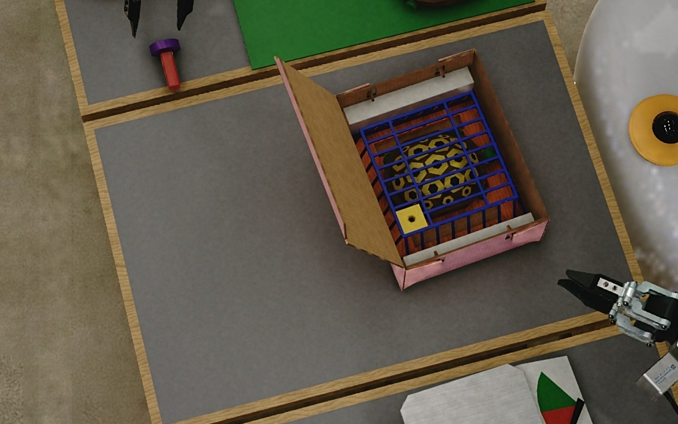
A string stretched from the cage at x=406, y=227 to the red rectangular handle at x=169, y=67 would measure 38 centimeters.
The vector from the surface at x=471, y=159 to the surface at x=585, y=361 has a length of 28 centimeters.
The z-distance from the camera to the cage at x=406, y=227 is 178 centimeters.
The estimated depth of the red rectangular handle at x=169, y=67 from the camera is 190 centimeters.
Measured from the camera, the surface at x=585, y=361 is 180 centimeters away.
The z-distance from the camera to the surface at x=471, y=159 is 183 centimeters.
